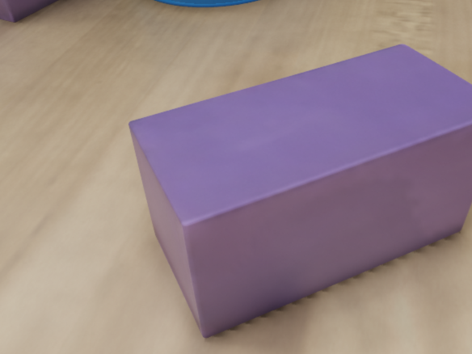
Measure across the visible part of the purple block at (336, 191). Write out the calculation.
True size ~ 5.1 cm
Edges: (302, 72), (360, 273)
Apparent size = sqrt((360 - 302)**2 + (273 - 72)**2) = 209 px
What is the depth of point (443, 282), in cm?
12.1
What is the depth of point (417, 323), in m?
0.113
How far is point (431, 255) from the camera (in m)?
0.127
